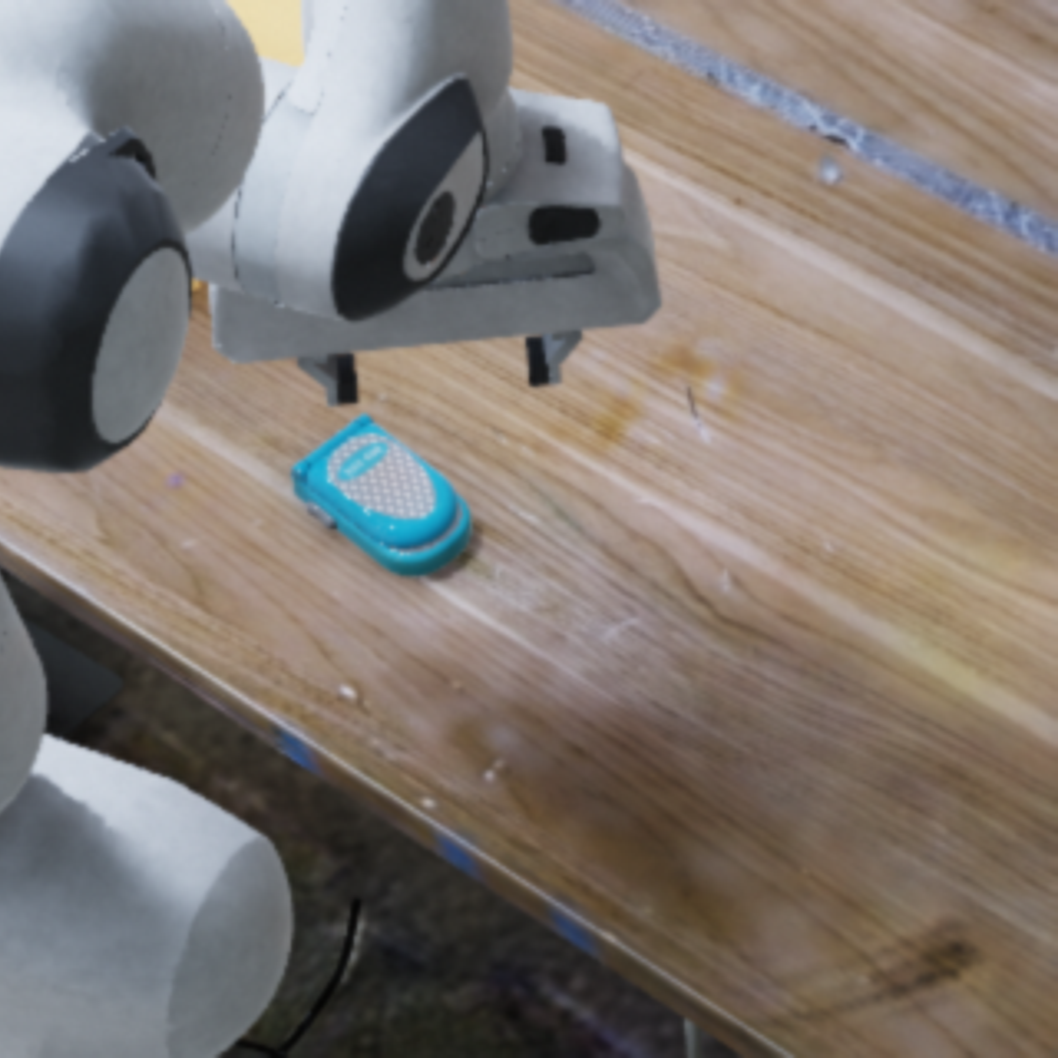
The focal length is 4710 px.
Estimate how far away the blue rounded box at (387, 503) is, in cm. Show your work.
Actual size ≈ 9.0 cm
Edge pixels: (317, 449), (455, 556)
Size in the image = √((455 - 317)² + (556 - 449)²) = 175 px
Depth = focal length × actual size / size in the image = 4710 × 9.0 / 175 = 242.2 cm
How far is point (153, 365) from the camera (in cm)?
153.6
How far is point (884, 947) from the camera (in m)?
2.161
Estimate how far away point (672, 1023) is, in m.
3.168
